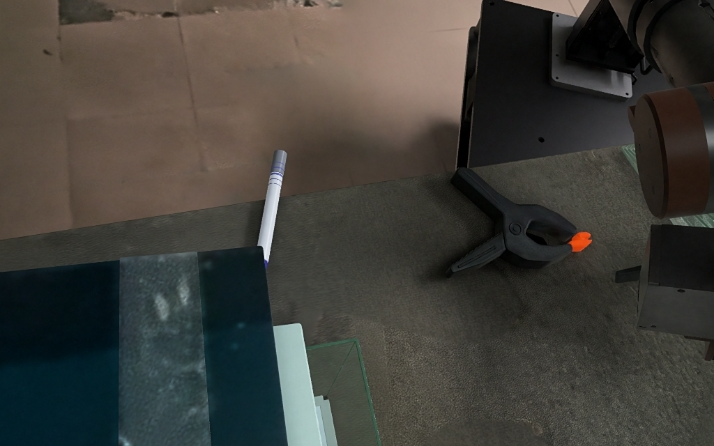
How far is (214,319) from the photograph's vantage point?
0.363 metres

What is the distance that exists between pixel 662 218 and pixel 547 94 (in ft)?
3.398

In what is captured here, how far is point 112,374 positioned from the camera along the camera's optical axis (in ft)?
1.119

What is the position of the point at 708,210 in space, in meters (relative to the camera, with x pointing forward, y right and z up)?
(0.261, 0.147, 0.005)

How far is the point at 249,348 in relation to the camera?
1.177 ft

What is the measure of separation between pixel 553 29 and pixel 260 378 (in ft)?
3.835

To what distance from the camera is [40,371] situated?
336 millimetres

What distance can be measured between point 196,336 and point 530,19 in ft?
3.897

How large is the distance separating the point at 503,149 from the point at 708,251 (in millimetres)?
800

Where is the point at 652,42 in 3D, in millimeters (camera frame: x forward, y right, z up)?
(344, 163, 100)

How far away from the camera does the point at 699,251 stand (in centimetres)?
38.7

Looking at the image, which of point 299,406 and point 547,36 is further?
point 547,36

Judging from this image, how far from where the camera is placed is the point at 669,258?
1.280 feet

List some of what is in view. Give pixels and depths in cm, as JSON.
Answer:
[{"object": "white marker pen", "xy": [268, 224], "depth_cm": 59.9}]

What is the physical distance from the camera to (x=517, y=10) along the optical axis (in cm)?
133.4

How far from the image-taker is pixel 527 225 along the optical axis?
2.070ft

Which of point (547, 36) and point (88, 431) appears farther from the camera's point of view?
point (547, 36)

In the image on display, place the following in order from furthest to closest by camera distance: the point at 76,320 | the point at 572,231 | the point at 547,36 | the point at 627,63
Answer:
the point at 547,36 > the point at 627,63 > the point at 572,231 > the point at 76,320
